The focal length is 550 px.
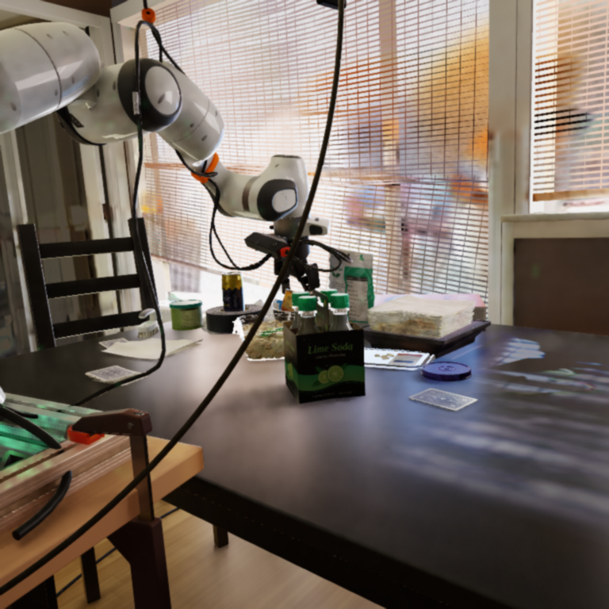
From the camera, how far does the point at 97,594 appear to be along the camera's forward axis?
153.9 centimetres

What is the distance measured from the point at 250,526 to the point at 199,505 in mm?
98

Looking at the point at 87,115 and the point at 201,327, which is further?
the point at 201,327

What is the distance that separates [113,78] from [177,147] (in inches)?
8.05

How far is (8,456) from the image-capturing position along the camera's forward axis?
0.54 m

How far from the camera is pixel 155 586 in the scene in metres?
0.54

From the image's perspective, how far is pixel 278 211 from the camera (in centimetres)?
115.9

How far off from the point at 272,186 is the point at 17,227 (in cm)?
101.2

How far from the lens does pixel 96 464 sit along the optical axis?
0.56m

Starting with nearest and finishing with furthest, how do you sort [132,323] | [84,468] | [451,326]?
[84,468], [451,326], [132,323]

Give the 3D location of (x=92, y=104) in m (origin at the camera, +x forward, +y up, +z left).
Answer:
(0.811, 0.295, 0.312)

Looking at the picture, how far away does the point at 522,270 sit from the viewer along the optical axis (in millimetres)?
1848

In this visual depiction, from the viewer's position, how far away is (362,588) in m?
0.59

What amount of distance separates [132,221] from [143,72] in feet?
3.91

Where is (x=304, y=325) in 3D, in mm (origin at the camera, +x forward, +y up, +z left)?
(871, -33, -1)

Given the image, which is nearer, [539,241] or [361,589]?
[361,589]

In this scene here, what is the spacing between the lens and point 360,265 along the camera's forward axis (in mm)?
1262
